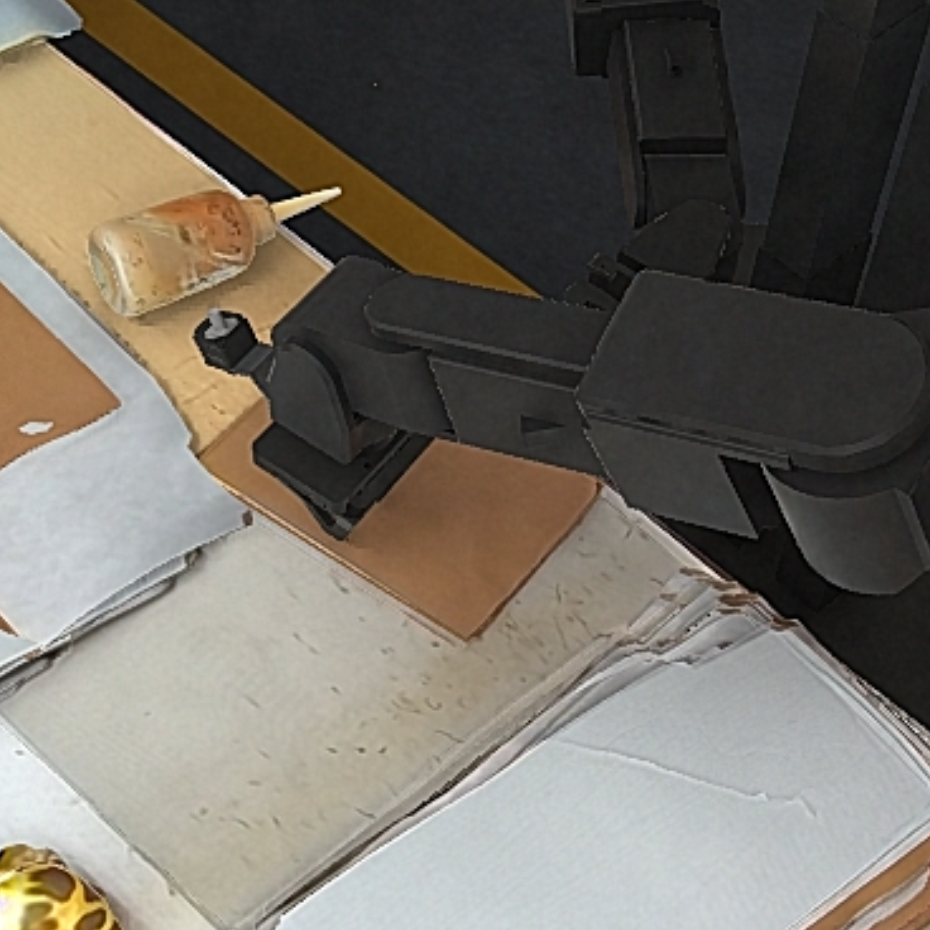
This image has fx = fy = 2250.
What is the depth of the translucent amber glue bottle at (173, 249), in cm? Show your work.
Physical span ≈ 11.0 cm
Edges: (93, 277), (257, 222)
Apparent span = √((257 - 93)² + (277 - 222)²) = 173 px
Distance = focal length · physical span / apparent span = 2250 · 11.0 / 173 = 143.1 cm
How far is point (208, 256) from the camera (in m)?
1.426
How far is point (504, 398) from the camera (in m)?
1.123
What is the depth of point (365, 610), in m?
1.333
